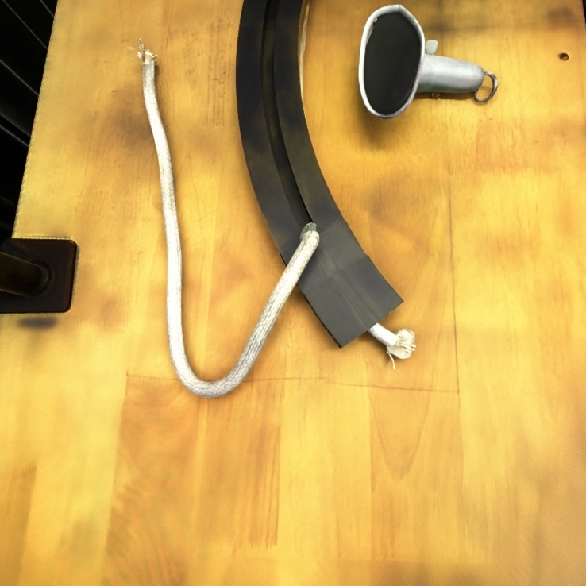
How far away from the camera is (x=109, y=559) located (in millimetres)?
291

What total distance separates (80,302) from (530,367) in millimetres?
428

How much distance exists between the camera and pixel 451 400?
0.962 feet

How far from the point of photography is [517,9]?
356mm

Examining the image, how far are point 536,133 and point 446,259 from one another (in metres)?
0.158

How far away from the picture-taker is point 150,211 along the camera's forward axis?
0.348m

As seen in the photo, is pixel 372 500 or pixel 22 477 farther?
pixel 22 477

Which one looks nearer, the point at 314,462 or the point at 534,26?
the point at 314,462

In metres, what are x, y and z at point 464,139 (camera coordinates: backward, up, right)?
(-0.335, 0.154, 0.172)

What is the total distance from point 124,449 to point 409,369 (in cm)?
27.1

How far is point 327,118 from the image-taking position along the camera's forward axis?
0.351 m

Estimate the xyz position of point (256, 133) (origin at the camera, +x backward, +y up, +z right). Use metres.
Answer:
(-0.320, 0.154, -0.036)

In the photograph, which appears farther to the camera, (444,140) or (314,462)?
(444,140)

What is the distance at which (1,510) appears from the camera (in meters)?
0.306

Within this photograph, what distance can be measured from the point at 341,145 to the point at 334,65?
97 millimetres

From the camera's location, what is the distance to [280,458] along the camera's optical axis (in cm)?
29.5

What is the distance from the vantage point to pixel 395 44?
0.312m

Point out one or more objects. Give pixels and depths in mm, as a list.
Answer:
- black curved track (291, 156): 312 mm
- white rope (171, 222): 330 mm
